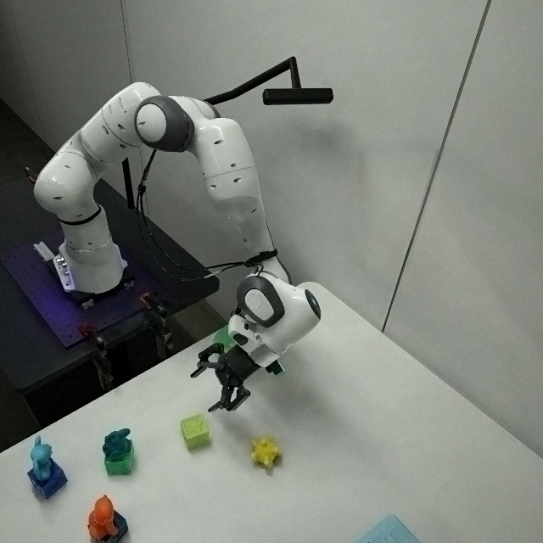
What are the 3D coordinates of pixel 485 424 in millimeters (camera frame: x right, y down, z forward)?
(568, 406, 1292)

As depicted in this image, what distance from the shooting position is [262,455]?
113.2 centimetres

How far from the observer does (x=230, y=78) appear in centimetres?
158.4

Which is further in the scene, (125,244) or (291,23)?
(125,244)

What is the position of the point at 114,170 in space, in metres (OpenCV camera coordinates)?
(-0.879, -0.566, 2.721)

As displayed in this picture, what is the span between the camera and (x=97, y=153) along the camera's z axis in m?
1.061

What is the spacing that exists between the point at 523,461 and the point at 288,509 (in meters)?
0.612

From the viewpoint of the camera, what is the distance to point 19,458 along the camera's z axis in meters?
1.131

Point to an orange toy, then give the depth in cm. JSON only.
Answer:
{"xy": [97, 529], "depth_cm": 96.6}

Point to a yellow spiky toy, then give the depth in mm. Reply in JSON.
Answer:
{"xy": [268, 448], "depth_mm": 1137}

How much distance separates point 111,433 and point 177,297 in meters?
0.449

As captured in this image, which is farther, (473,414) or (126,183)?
(126,183)

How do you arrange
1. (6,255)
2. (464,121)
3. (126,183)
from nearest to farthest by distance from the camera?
(464,121)
(6,255)
(126,183)

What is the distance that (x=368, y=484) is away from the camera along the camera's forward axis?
1147mm

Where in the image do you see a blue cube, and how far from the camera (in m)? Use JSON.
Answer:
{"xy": [55, 472], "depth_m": 1.061}

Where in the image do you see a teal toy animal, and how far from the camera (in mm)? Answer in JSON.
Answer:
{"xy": [114, 441], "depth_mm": 1062}

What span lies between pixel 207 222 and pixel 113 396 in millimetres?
1010

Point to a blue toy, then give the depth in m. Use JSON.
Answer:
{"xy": [44, 456], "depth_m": 1.006}

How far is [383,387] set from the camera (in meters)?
1.358

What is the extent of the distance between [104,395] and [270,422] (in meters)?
0.437

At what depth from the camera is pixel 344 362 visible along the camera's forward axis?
1.412m

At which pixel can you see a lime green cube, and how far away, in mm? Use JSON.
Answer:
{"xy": [190, 430], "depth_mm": 1156}

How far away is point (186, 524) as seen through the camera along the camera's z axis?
1050 mm
